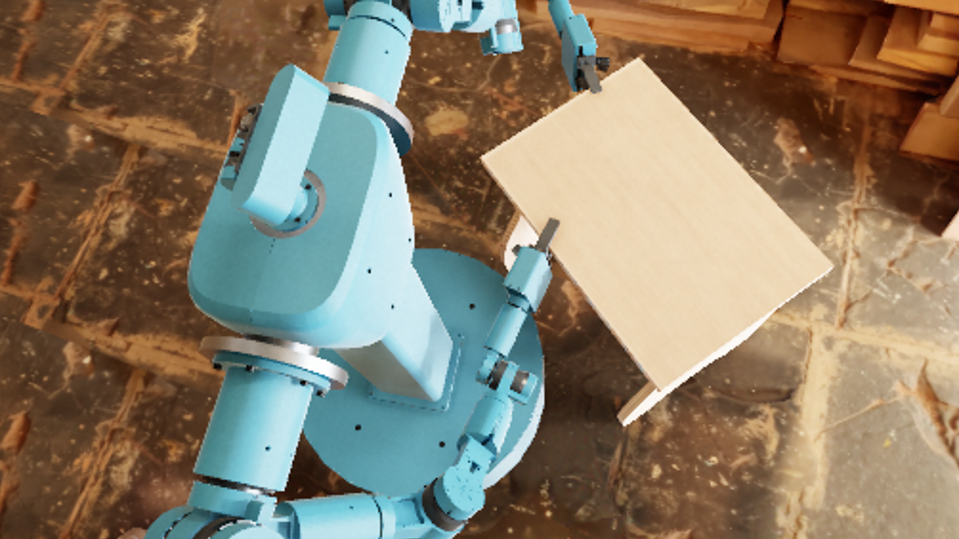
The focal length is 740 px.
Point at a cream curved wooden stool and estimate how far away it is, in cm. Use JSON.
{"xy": [616, 192], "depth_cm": 143.5}
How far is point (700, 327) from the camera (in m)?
1.324
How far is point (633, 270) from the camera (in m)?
1.373
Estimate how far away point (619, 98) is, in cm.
151.3
